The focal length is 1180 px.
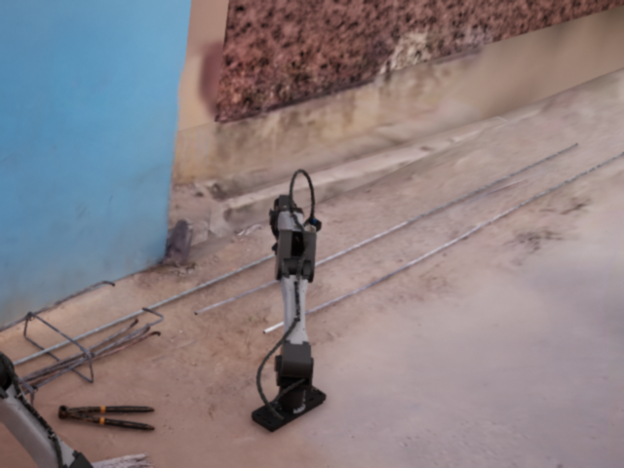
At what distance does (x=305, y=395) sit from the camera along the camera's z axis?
9.251 feet

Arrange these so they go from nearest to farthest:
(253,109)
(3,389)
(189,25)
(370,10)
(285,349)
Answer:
(3,389), (285,349), (189,25), (253,109), (370,10)

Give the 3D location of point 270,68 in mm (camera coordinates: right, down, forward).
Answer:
(-119, -475, 3379)

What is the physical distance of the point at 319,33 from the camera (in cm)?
348.4

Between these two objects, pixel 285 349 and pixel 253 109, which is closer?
pixel 285 349

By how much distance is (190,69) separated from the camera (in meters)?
3.13

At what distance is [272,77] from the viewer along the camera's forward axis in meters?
3.40

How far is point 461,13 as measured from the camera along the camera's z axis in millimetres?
4043

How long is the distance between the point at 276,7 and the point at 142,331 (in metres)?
0.99

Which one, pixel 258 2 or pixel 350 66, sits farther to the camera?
pixel 350 66

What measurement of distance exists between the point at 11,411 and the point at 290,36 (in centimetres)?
155.6

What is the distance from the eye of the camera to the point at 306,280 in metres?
2.86

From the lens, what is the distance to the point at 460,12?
4.04 metres

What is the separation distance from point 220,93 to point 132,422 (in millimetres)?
1025

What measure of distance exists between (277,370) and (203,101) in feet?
2.85

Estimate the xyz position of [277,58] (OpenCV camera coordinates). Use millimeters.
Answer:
(-100, -506, 3382)

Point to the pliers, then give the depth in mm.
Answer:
[75,413], 2654 mm

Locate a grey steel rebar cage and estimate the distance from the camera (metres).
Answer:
[27,317], 2.857 metres

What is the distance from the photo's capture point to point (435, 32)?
3.97m
